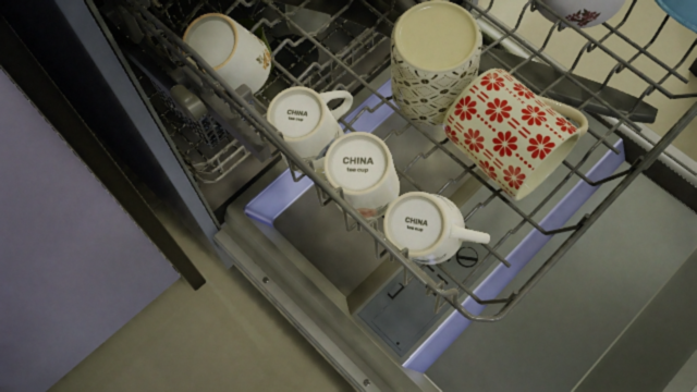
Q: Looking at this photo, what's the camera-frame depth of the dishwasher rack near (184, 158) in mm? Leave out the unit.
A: 981
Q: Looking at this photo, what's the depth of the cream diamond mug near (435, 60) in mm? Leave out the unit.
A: 589
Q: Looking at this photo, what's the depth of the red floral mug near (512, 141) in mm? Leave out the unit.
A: 577
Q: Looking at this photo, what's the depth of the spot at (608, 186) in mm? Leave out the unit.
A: 1007
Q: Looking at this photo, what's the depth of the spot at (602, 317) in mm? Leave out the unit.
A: 929
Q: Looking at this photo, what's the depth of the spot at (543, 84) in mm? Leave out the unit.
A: 720
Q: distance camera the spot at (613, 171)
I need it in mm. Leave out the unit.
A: 1016
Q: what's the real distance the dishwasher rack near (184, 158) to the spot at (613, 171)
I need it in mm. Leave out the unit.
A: 626
